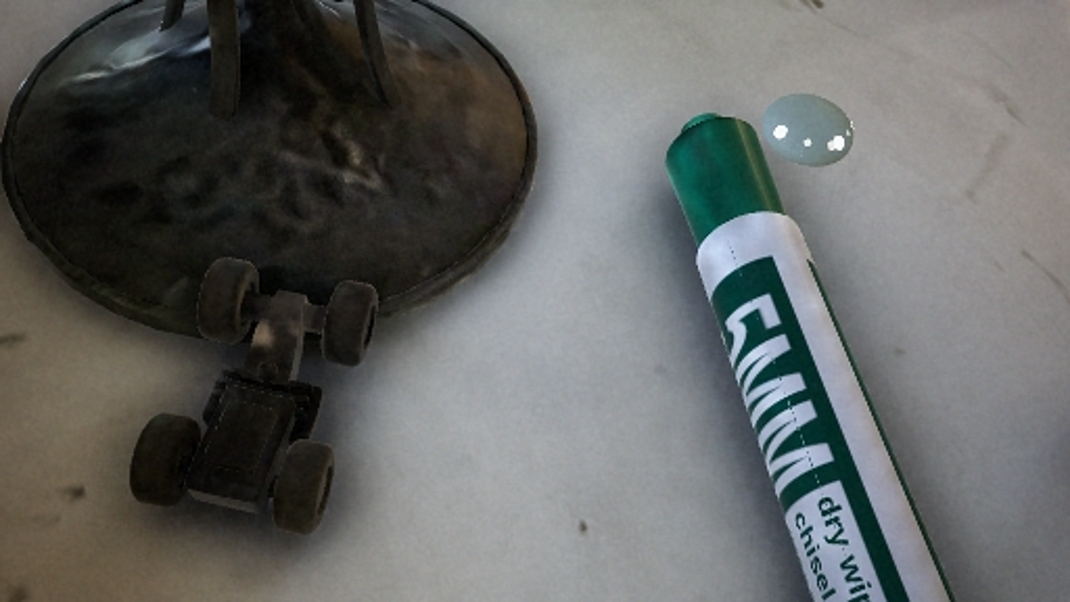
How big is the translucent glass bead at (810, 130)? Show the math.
True size ≈ 1.7 cm
Opposite edges: (763, 130), (852, 130)
Apparent size = 852 - 763 = 89 px
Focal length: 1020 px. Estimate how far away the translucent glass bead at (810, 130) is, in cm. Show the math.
Depth = focal length · true size / apparent size = 1020 · 1.7 / 89 = 19.5 cm
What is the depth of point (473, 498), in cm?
14.8
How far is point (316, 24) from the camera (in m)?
0.17
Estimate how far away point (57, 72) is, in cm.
18.3
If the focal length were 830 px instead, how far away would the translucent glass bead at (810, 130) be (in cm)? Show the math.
Depth = focal length · true size / apparent size = 830 · 1.7 / 89 = 15.9 cm
